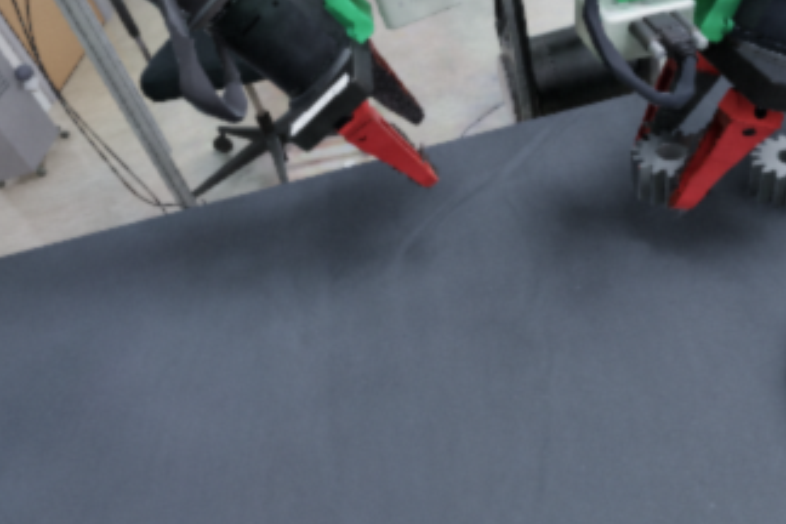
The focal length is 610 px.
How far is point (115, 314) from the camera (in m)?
0.458
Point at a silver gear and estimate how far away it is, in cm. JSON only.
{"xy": [661, 156], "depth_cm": 35.3}
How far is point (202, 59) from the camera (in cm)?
168.2
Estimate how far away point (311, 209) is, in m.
0.485
